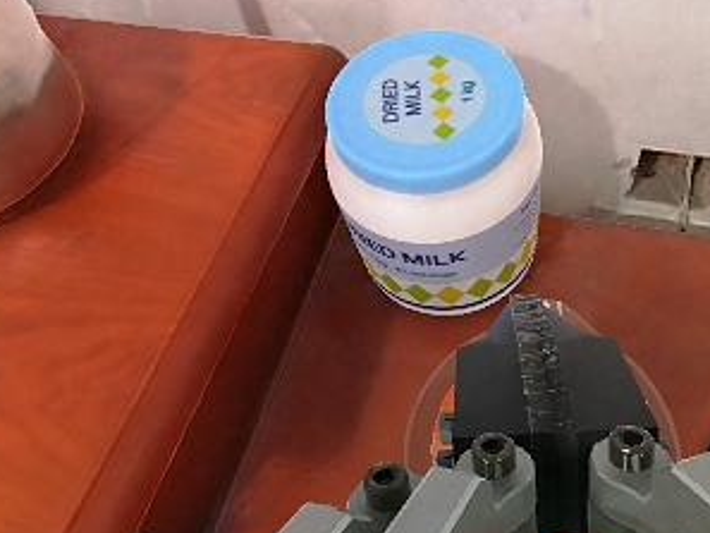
Question: Find the distance between the white tub at (398, 233) and the camera. Measure in centimeters. Leave out the unit.
Answer: 34.6

Question: What's the range from the camera to the spot at pixel (682, 364), in centimeters? Leave out the unit.
Answer: 38.1

Question: Tell me how far into the scene the spot at pixel (209, 285) sits, measured from the camera. Measure in centimeters. Leave out the unit.
Answer: 33.0

Question: What's the distance to the spot at pixel (5, 8) from the camera position, in centimeters? Leave out the unit.
Answer: 33.5

Question: Does the spot at pixel (388, 103) appear closer to the camera than the spot at pixel (326, 89) in this picture? Return a boolean.
Answer: True

